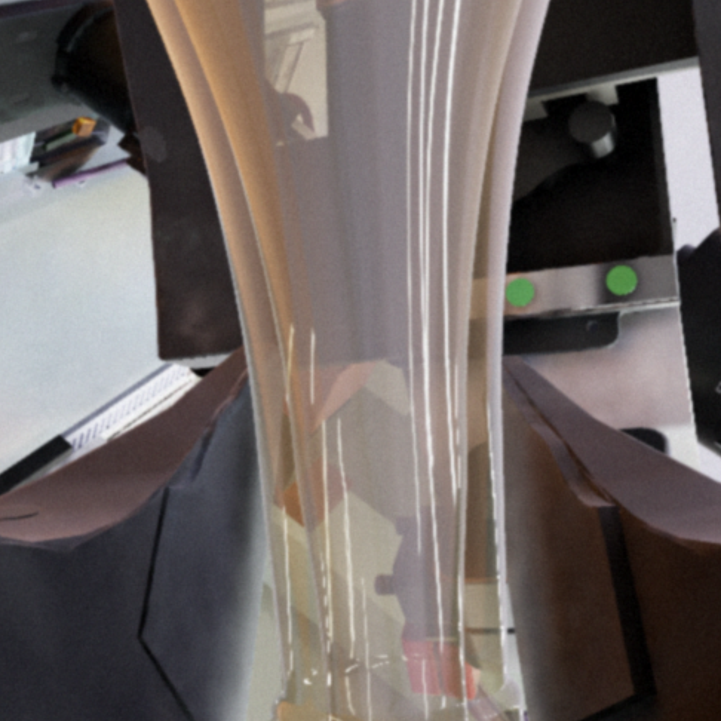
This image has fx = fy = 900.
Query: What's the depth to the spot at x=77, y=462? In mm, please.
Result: 91 millimetres
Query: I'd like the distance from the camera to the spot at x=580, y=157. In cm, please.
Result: 18.7 centimetres
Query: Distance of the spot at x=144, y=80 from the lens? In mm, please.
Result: 169 millimetres
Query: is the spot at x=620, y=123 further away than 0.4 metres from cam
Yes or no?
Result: No
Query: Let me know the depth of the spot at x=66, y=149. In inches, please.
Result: 25.2 inches
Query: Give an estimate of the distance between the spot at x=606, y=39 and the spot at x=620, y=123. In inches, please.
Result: 0.8 inches
